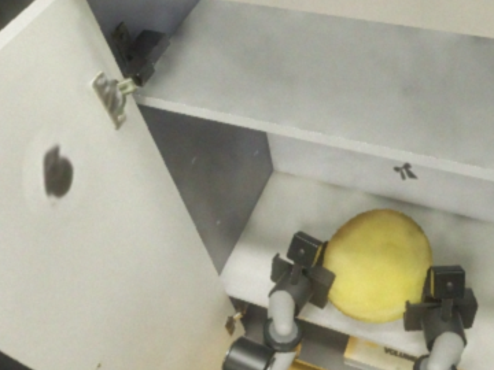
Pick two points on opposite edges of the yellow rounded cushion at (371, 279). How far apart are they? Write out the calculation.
Actual span ≈ 19.1 cm
Edges: (358, 319), (394, 211)
Span in pixels = sqrt((394 - 358)^2 + (319 - 211)^2) = 114 px
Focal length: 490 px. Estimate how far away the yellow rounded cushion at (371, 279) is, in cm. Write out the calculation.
Distance = focal length * actual span / span in pixels = 490 * 19.1 / 114 = 82.1 cm
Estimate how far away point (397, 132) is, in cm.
46.3
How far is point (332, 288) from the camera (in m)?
0.77
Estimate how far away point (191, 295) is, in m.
0.76
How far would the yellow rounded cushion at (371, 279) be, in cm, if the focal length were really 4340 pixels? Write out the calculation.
Distance = focal length * actual span / span in pixels = 4340 * 19.1 / 114 = 727.1 cm
